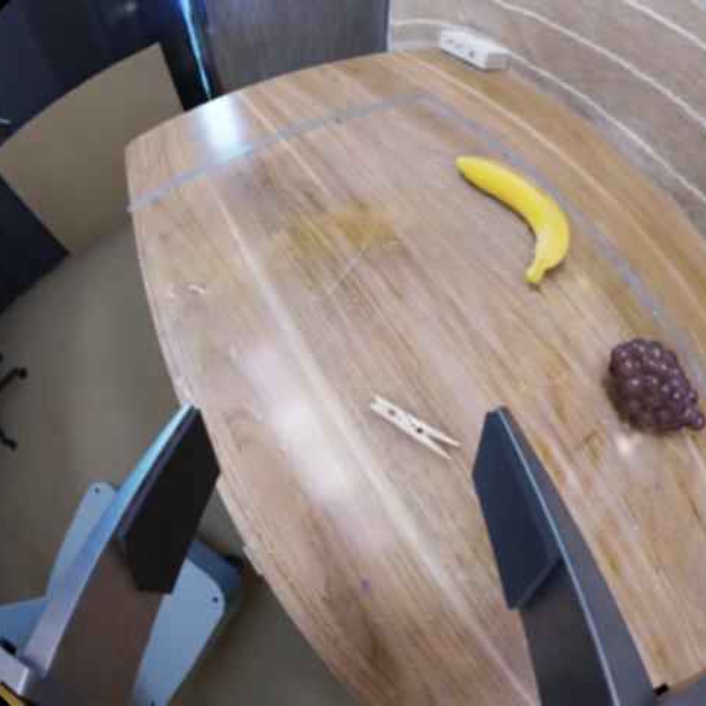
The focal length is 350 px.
Query: In order to align with the purple toy grapes at (649, 393), should the arm translate left or right? Tell me briefly.
Result: From what I can see, right.
Query: In the wrist camera image, what side-to-side and up-down translation aligns the tool tip with the yellow toy banana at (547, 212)? Answer in a sentence.
Result: Jog 18.8 centimetres to the right and 6.6 centimetres up.
Query: Under 7 centimetres from my fingertips to the wooden clothespin? Reply YES or NO.
Result: NO
Query: need to line the fingers up with point (674, 422), which way, left or right? Tell me briefly.
Result: right
Query: What's the left/right, up/down, in/out move that gets the jaws onto point (464, 540)? Reply in plain English.
Result: To get to point (464, 540): 7.8 centimetres to the right, 15.0 centimetres down and 5.8 centimetres forward.
